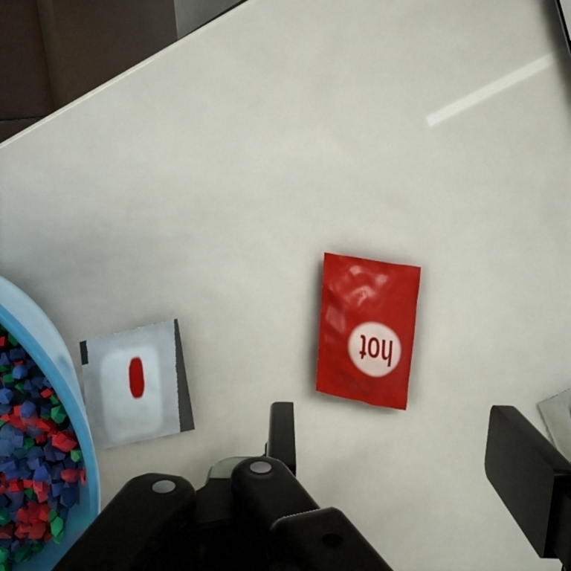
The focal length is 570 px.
**How far is the grey packet located at <123, 397> from the small red packet located at <388, 292>? No need to be exact.**
12 centimeters

**Camera distance of the small red packet located at <388, 292>? No need to be exact.**
22 centimeters

**How far back from the lens is the point at <434, 9>? No need to be exact.**
20 centimeters

